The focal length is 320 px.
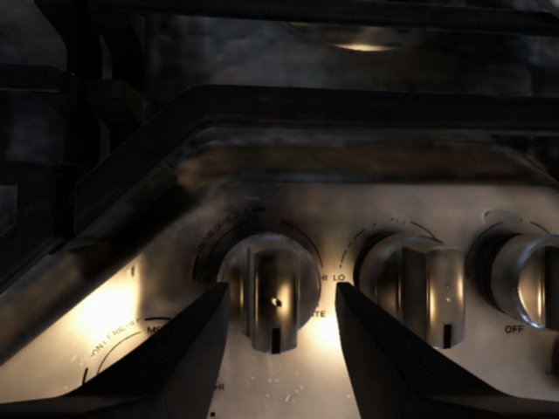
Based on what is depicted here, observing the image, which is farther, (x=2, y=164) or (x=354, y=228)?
(x=354, y=228)

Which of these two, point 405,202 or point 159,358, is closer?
point 159,358

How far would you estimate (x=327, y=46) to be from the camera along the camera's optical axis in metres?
0.19

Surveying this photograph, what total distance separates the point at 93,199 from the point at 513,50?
252mm

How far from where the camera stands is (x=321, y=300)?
0.501 feet

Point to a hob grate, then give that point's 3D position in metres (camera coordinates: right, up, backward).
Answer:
[110,182], at (-0.060, 0.010, -0.116)

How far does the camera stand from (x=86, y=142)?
0.471 ft

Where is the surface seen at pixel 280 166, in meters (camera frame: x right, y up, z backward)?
(0.001, 0.021, -0.157)

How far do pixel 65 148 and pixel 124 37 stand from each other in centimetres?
5.4

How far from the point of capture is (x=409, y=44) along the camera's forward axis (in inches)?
7.85

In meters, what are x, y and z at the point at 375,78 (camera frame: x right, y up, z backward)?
(0.058, 0.079, -0.196)

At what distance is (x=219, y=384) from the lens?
0.15 meters

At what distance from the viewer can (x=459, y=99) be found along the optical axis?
0.13 metres

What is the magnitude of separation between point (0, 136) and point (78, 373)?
0.412 ft

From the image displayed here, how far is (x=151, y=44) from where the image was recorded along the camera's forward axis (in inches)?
7.27

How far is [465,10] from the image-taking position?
0.13 meters

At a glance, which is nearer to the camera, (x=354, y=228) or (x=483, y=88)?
(x=354, y=228)

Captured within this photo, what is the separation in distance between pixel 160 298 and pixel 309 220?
76 mm
